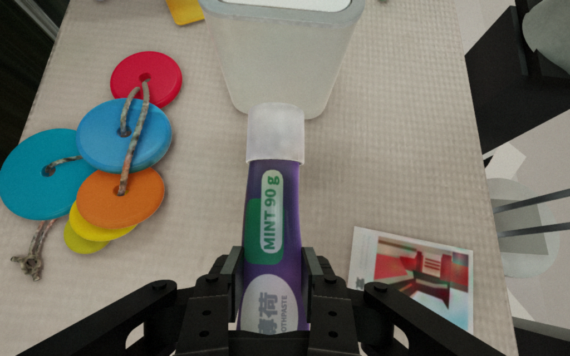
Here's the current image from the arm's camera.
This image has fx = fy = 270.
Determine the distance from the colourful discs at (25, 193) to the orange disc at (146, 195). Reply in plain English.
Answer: The distance separating the colourful discs at (25, 193) and the orange disc at (146, 195) is roughly 14.7 cm.
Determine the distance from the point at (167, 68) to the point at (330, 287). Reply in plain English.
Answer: The distance separating the point at (167, 68) and the point at (330, 287) is roughly 38.2 cm.
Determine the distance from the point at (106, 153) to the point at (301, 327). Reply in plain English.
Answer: The distance separating the point at (106, 153) and the point at (301, 327) is roughly 29.4 cm.
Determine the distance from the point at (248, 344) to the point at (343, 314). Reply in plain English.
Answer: The distance separating the point at (248, 344) and the point at (343, 314) is roughly 2.8 cm.
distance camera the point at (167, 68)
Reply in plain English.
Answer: The point at (167, 68) appears at a camera distance of 37.8 cm.
